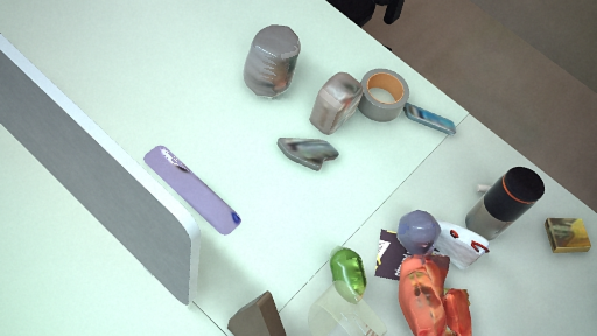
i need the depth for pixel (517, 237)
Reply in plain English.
The estimated depth of pixel (517, 237) from the camera is 1.189 metres.

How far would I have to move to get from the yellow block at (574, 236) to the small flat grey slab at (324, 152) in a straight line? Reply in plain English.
The yellow block at (574, 236) and the small flat grey slab at (324, 152) sit about 0.506 metres from each other.

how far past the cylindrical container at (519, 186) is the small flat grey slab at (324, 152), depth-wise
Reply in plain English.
The front-to-back separation from the cylindrical container at (519, 186) back to the small flat grey slab at (324, 152) is 0.157 metres.

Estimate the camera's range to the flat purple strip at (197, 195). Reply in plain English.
Relative to the camera, the flat purple strip at (197, 195) sits at a depth of 1.105 metres.

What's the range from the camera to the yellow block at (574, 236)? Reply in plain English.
The yellow block at (574, 236) lies at roughly 1.182 metres from the camera.

